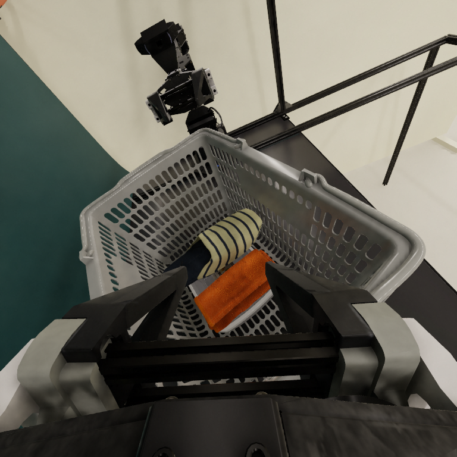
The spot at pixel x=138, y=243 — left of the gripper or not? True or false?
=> True.
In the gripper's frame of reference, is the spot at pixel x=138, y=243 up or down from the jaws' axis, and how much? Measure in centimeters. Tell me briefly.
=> Move the gripper 14.8 centimeters down.
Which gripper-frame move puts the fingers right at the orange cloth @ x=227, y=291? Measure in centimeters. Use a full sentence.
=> The end effector reaches the orange cloth @ x=227, y=291 with its fingertips after moving 0.2 centimeters to the right, 16.3 centimeters down and 16.0 centimeters forward.
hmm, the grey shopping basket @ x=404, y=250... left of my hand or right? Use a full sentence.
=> With respect to the fingers, the grey shopping basket @ x=404, y=250 is located on the right.
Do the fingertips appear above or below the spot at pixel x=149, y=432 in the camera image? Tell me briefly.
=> In the camera image, the fingertips are above the spot at pixel x=149, y=432.
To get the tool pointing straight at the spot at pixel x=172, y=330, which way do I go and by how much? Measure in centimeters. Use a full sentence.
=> The gripper is lined up with the spot at pixel x=172, y=330 once it moves 9.4 centimeters to the left and 21.7 centimeters down.
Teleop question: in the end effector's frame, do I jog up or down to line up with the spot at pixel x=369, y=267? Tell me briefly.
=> You'd move down.
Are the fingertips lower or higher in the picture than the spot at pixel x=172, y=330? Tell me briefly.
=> The fingertips are higher in the picture.
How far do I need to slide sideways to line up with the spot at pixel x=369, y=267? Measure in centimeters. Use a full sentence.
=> Taken left-right from the claw, the spot at pixel x=369, y=267 is located 17.5 centimeters to the right.
